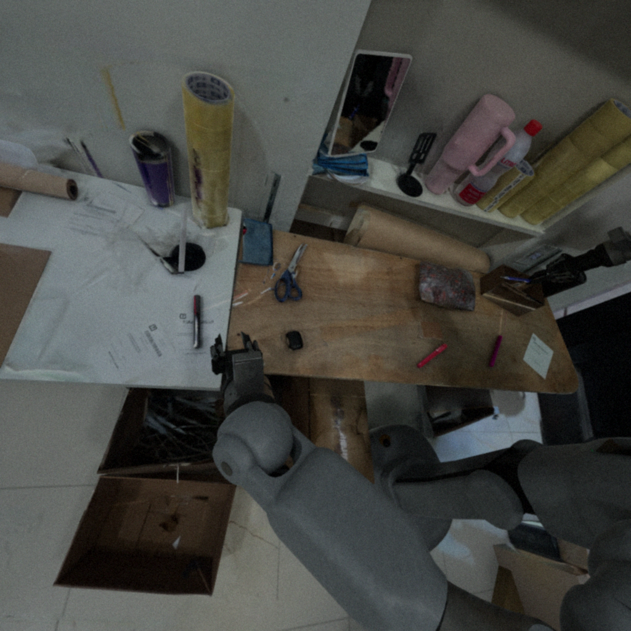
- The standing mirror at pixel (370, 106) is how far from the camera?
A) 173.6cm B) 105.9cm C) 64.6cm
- C
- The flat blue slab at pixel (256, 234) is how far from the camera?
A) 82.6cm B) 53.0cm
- A
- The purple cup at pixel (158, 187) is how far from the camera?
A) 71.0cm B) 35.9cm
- A
